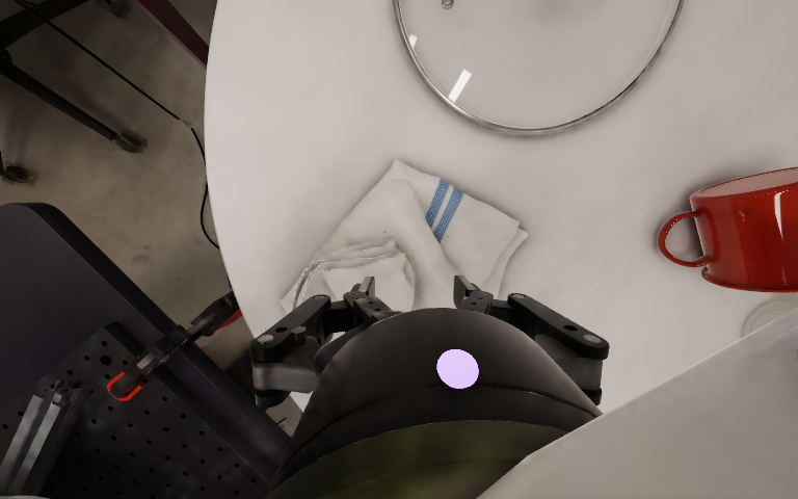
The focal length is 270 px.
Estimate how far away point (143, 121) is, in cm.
94.0
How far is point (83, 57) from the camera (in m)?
0.90
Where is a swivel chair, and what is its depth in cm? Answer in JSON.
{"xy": [21, 23], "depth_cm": 76.9}
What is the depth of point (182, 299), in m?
1.06
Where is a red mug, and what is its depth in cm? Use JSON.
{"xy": [755, 252], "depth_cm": 21.1}
